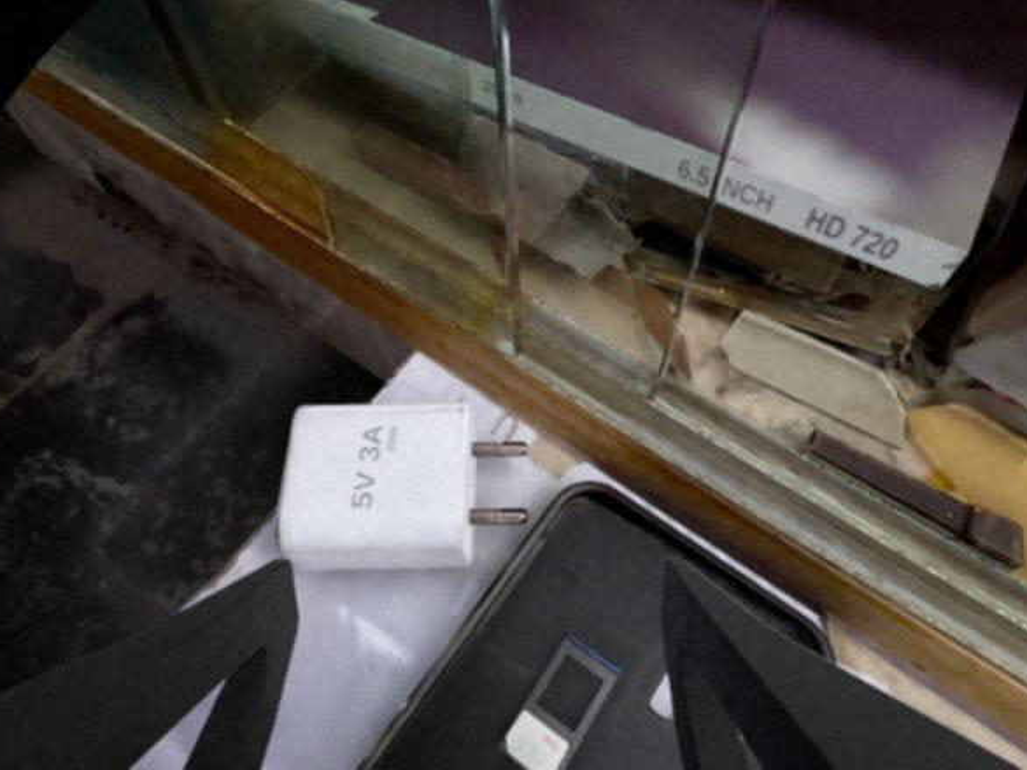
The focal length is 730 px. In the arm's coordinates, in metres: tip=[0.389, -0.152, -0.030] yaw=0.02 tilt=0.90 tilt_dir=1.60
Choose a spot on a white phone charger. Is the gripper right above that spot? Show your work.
White phone charger: at (419, 486)
Spot straight below the gripper: (499, 647)
Offset right in the image ≈ -0.019 m
Offset up in the image ≈ 0.034 m
Image right, in the arm's axes = (cos(yaw), sin(yaw)) = (cos(0.02), sin(0.02)) = (1.000, 0.020)
Image up, in the arm's axes = (-sin(yaw), cos(yaw)) = (-0.020, 1.000)
Move = offset right × image right + offset up × image up = -0.019 × (1.000, 0.020) + 0.034 × (-0.020, 1.000) = (-0.020, 0.034) m
New position = tip + move = (0.389, -0.152) + (-0.020, 0.034) = (0.369, -0.118) m
Length of the move = √((-0.020)² + 0.034²) = 0.039 m
Lined up (within 0.02 m)? 0.039 ≥ 0.02, so no
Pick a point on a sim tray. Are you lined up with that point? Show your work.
Sim tray: at (544, 739)
Spot straight below the gripper: (499, 647)
Offset right in the image ≈ 0.011 m
Offset up in the image ≈ -0.020 m
Image right, in the arm's axes = (cos(yaw), sin(yaw)) = (cos(0.02), sin(0.02)) = (1.000, 0.020)
Image up, in the arm's axes = (-sin(yaw), cos(yaw)) = (-0.020, 1.000)
Move = offset right × image right + offset up × image up = 0.011 × (1.000, 0.020) + (-0.020) × (-0.020, 1.000) = (0.011, -0.020) m
New position = tip + move = (0.389, -0.152) + (0.011, -0.020) = (0.400, -0.172) m
Length of the move = √(0.011² + (-0.020)²) = 0.023 m
Lined up (within 0.02 m)? 0.023 ≥ 0.02, so no
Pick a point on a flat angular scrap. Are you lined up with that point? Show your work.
Flat angular scrap: at (835, 316)
Spot straight below the gripper: (499, 647)
Offset right in the image ≈ 0.092 m
Offset up in the image ≈ 0.080 m
Image right, in the arm's axes = (cos(yaw), sin(yaw)) = (cos(0.02), sin(0.02)) = (1.000, 0.020)
Image up, in the arm's axes = (-sin(yaw), cos(yaw)) = (-0.020, 1.000)
Move = offset right × image right + offset up × image up = 0.092 × (1.000, 0.020) + 0.080 × (-0.020, 1.000) = (0.090, 0.082) m
New position = tip + move = (0.389, -0.152) + (0.090, 0.082) = (0.479, -0.070) m
Length of the move = √(0.090² + 0.082²) = 0.122 m
Lined up (within 0.02 m)? 0.122 ≥ 0.02, so no
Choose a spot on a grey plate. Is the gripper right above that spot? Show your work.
Grey plate: at (772, 342)
Spot straight below the gripper: (499, 647)
Offset right in the image ≈ 0.078 m
Offset up in the image ≈ 0.079 m
Image right, in the arm's axes = (cos(yaw), sin(yaw)) = (cos(0.02), sin(0.02)) = (1.000, 0.020)
Image up, in the arm's axes = (-sin(yaw), cos(yaw)) = (-0.020, 1.000)
Move = offset right × image right + offset up × image up = 0.078 × (1.000, 0.020) + 0.079 × (-0.020, 1.000) = (0.076, 0.081) m
New position = tip + move = (0.389, -0.152) + (0.076, 0.081) = (0.465, -0.071) m
Length of the move = √(0.076² + 0.081²) = 0.111 m
Lined up (within 0.02 m)? 0.111 ≥ 0.02, so no
